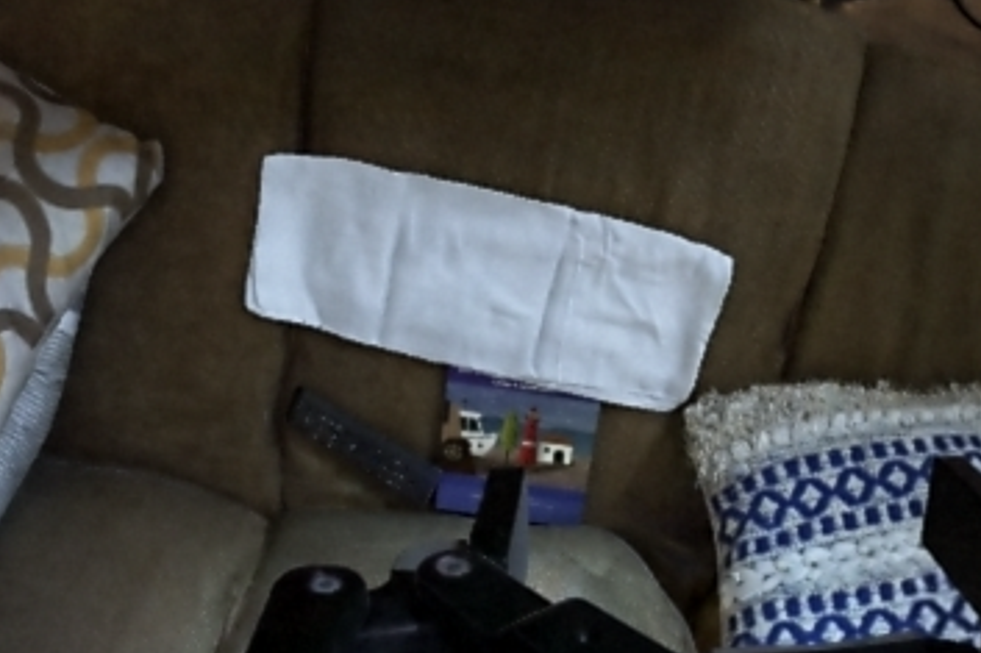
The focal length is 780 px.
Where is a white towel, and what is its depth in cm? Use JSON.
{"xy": [476, 243], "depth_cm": 74.0}
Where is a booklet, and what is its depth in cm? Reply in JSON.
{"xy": [526, 429], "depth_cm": 79.0}
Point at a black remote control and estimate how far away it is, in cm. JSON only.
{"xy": [326, 429], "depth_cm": 78.2}
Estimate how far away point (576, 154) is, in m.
0.716
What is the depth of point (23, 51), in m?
0.677
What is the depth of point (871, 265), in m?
0.764
